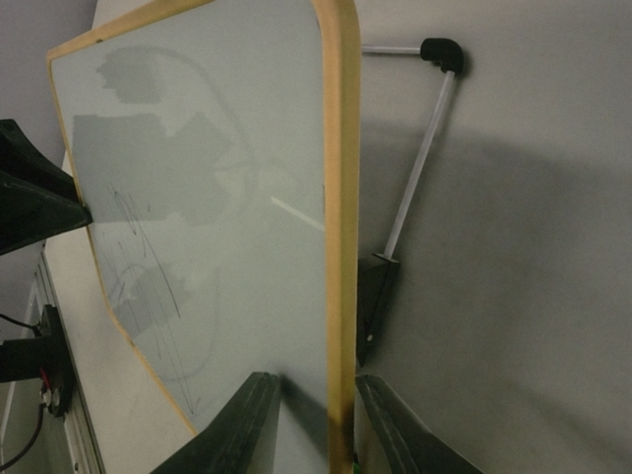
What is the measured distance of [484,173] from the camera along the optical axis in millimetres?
168

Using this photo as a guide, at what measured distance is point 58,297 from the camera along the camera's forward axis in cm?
67.7

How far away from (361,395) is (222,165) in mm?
76

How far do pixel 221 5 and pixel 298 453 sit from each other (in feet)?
0.436

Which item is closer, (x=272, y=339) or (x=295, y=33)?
(x=295, y=33)

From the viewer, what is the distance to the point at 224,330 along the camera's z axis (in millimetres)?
149

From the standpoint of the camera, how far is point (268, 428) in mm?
96

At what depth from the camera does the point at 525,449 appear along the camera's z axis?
0.148m

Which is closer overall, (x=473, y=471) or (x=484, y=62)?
(x=473, y=471)

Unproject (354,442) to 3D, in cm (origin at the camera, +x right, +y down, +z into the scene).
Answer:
(2.0, 10.8, 20.4)

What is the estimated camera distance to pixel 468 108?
17.5cm

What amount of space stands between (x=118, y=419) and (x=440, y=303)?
420mm

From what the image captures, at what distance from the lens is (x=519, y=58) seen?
0.161 metres

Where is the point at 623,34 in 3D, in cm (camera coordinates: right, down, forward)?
(10.8, -7.1, 13.7)

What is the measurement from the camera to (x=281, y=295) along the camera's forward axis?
109 mm

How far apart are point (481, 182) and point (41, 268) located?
0.902 meters

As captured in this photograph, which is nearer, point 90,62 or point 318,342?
point 318,342
